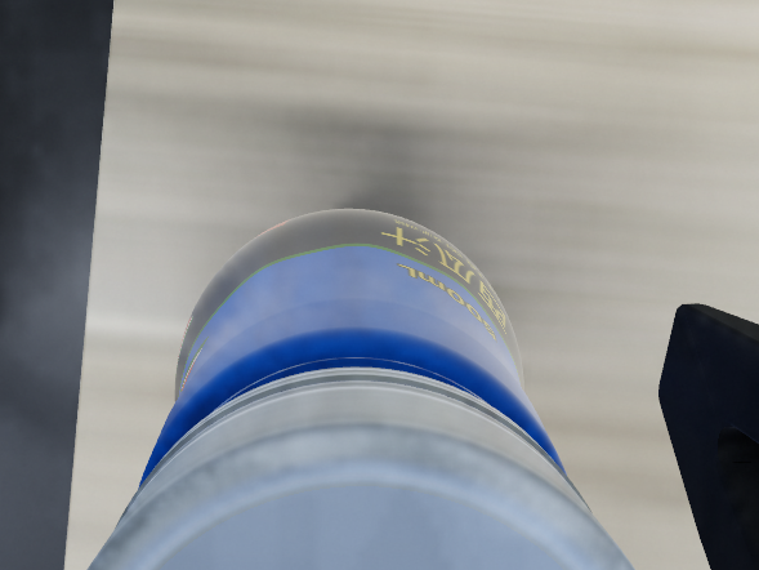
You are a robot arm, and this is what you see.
Q1. Check whether the end effector's approach axis comes within 4cm of the point at <211, 337>. True or false?
A1. true

Q2. how far is the point at <295, 249> away from the gripper tips
A2. About 4cm from the point at <295, 249>.

Q3. The blue drink bottle @ <365, 281> closer than 3cm to the fingertips? True or false?
A3. true

Q4. Would the tool's pointing direction hit within 2cm of the point at <373, 267>? True or false?
A4. true

